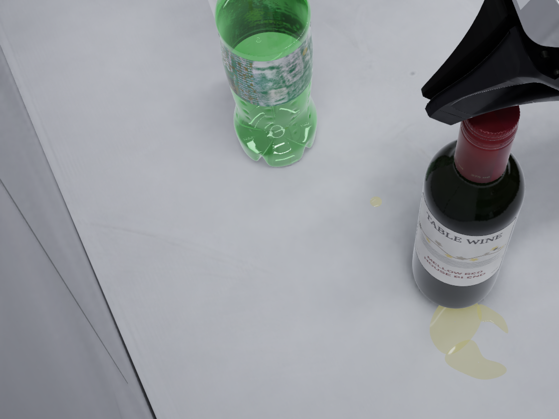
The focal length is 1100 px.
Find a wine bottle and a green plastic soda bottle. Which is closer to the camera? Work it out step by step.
Wine bottle: pixel (451, 214), depth ≈ 64.4 cm
Green plastic soda bottle: pixel (265, 98), depth ≈ 73.6 cm
Compare the depths: 64.4 < 73.6
Closer: wine bottle
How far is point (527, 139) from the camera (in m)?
0.838
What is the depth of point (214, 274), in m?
0.791
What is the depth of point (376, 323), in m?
0.770
